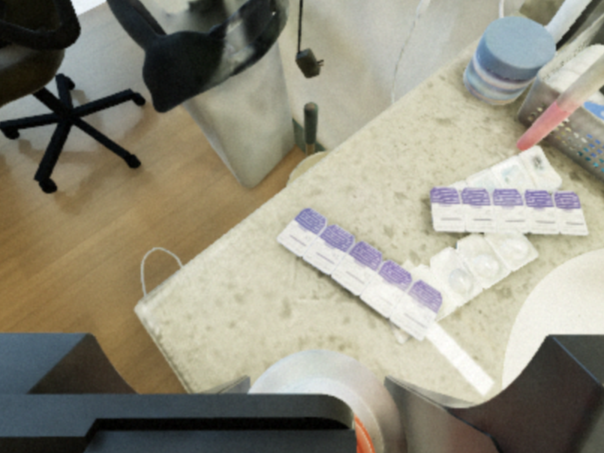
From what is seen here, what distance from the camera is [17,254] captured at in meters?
1.270

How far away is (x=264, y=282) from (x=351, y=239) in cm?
8.6

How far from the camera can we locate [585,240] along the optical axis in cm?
27.5

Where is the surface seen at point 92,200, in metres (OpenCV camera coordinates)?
(-0.846, -0.108, 1.334)

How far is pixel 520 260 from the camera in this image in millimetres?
264

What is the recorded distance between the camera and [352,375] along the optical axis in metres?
0.120

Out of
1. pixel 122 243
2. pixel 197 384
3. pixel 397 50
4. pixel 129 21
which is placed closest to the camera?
pixel 197 384

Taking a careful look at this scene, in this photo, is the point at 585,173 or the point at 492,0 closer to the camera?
the point at 585,173

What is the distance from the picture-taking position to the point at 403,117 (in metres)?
0.332

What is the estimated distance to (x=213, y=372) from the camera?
0.257 metres

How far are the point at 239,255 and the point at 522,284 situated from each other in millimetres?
253

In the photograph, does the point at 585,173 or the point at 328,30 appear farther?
the point at 328,30

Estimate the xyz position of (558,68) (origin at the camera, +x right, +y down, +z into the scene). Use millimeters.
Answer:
(266, -164, 304)

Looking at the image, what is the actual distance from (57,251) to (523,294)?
1.504 m

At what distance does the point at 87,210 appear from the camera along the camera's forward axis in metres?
1.318

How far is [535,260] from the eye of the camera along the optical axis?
0.892ft

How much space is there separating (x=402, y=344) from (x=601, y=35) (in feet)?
1.320
